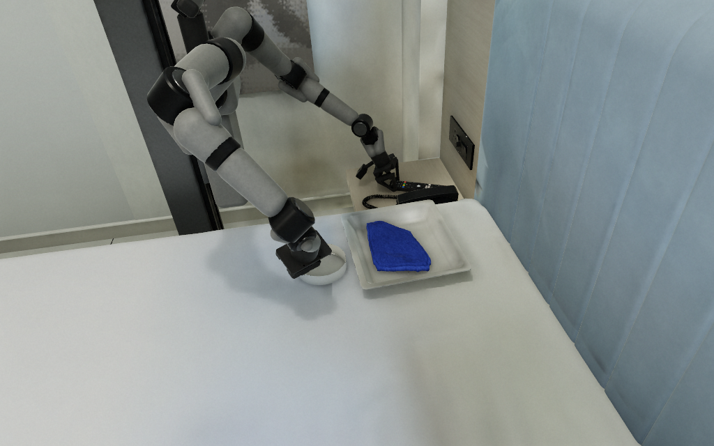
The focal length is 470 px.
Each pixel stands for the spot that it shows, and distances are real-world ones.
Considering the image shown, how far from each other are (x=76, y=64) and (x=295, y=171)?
0.917 meters

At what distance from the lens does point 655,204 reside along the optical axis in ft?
2.051

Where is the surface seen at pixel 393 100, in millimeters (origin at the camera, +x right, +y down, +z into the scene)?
(154, -517, 1987)

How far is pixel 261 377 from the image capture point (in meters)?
0.870

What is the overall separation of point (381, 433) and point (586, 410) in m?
0.341

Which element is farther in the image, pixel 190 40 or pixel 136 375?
pixel 190 40

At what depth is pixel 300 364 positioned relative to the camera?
889mm

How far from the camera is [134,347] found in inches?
37.14

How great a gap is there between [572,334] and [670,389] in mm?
244

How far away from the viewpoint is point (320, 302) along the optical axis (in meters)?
1.010

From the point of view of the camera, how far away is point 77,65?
1729 millimetres

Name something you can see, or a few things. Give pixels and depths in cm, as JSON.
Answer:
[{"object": "black telephone", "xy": [417, 196], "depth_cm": 153.7}, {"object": "black wall switch panel", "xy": [454, 125], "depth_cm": 158.6}, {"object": "white tray", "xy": [424, 221], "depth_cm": 120.8}, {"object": "blue cloth", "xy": [393, 241], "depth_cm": 112.6}]

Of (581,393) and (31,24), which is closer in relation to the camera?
(581,393)

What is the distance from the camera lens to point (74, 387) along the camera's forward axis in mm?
875

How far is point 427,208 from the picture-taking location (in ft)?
3.979

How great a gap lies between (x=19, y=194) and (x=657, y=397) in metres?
2.301

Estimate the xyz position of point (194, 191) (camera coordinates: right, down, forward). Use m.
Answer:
(-0.456, -0.087, 1.330)

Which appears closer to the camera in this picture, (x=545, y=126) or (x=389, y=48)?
(x=545, y=126)
